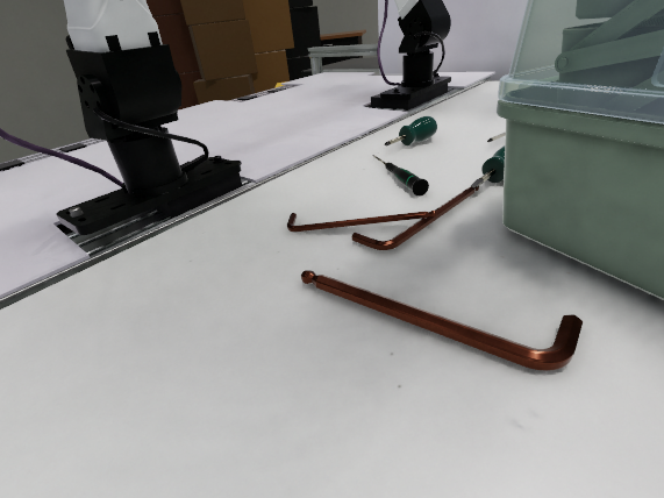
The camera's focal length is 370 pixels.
Okay, the dark green stubby screwdriver at 420,127 versus the brown thick hex key at 395,307: which one's closer to the camera?
brown thick hex key
Of the brown thin hex key at 408,215 and the spot at 257,372, is the latter farther from the camera? Return a boolean.
False
From the camera, how far is the spot at 166,139? (in cm)
40.5
checking depth order, the spot at 113,296 or the spot at 332,333 nearer the camera?
spot at 332,333
Looking at this photo, what's the depth of the spot at 45,347? (in cm)
25.5
